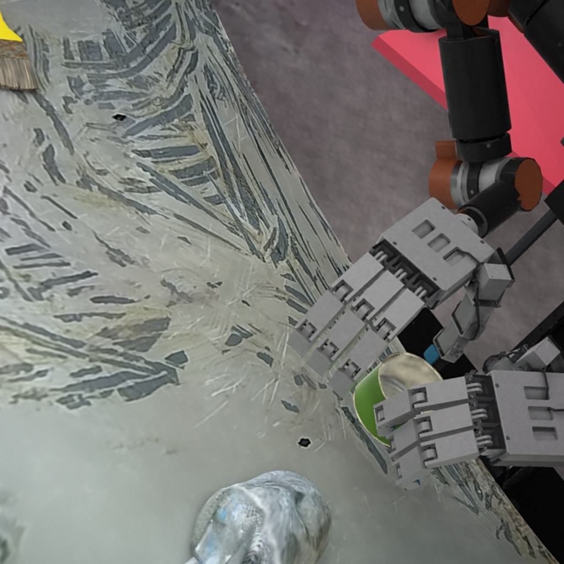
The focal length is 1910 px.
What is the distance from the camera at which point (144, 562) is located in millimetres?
2075

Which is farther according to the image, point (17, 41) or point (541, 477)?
point (541, 477)

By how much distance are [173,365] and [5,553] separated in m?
0.336

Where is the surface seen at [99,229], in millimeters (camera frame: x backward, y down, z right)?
(-2301, -63, -220)

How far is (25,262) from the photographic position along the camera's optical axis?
2.215 metres

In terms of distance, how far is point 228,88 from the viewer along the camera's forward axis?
2.586 metres

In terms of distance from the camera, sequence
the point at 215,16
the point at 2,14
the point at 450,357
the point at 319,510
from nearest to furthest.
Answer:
the point at 319,510
the point at 450,357
the point at 2,14
the point at 215,16

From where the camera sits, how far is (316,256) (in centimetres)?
247.6

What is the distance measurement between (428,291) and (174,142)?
45.4 centimetres

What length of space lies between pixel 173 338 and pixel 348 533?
12.18 inches

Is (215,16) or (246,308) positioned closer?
(246,308)

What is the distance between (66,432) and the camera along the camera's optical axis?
2.111 meters

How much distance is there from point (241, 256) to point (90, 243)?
214 millimetres

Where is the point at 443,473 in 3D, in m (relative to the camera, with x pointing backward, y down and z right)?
(-2.376, 0.239, 0.200)

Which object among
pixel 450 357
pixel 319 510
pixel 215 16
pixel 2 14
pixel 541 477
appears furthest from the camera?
pixel 541 477

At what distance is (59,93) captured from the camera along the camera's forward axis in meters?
2.410

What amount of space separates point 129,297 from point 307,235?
0.323 meters

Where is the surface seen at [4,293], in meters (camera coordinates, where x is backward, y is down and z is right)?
(-2.176, 0.013, -0.316)

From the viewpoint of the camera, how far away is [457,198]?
7.929 feet

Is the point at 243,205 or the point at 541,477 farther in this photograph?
the point at 541,477

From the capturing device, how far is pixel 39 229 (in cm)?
225.5

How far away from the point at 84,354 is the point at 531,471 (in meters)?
1.262

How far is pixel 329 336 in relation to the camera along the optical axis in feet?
7.111
